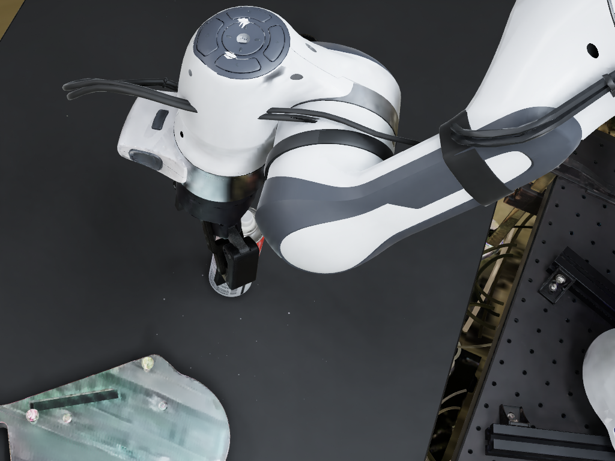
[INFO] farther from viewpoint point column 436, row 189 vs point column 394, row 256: Point column 394, row 256.
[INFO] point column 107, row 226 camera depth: 1.28 meters.
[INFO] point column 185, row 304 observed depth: 1.25 meters.
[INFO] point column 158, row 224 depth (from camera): 1.29 meters.
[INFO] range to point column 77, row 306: 1.22 meters.
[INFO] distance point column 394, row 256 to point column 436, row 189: 0.60 meters.
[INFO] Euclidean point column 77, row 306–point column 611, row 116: 0.73 meters.
